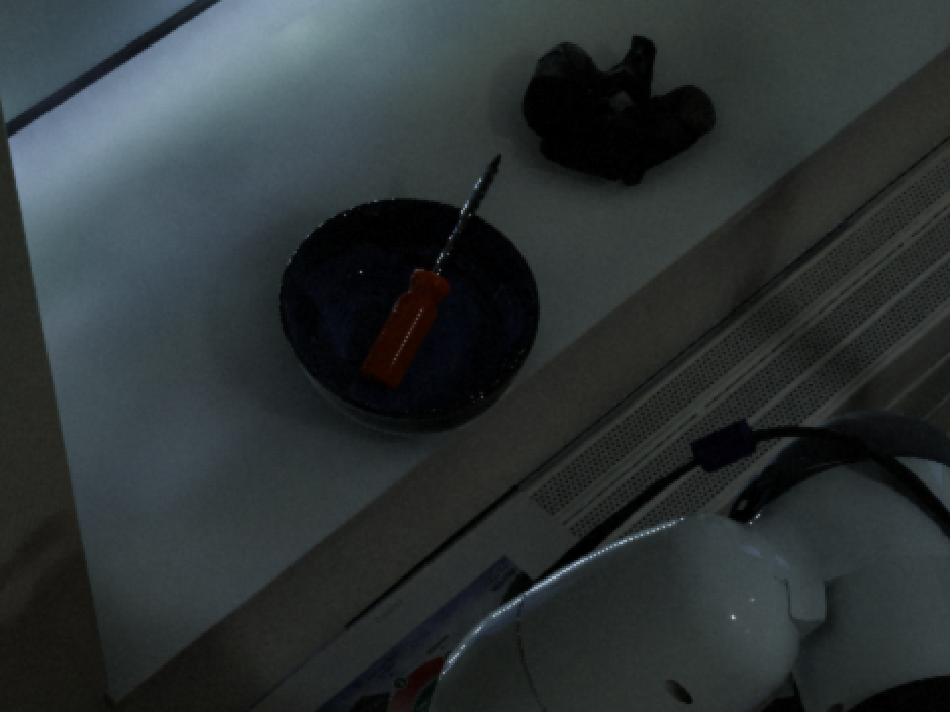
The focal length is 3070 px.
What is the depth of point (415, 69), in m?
2.40
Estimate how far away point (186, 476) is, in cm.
217.0
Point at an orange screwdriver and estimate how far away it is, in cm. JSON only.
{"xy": [393, 363], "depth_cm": 218.2}
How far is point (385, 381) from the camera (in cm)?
218.1
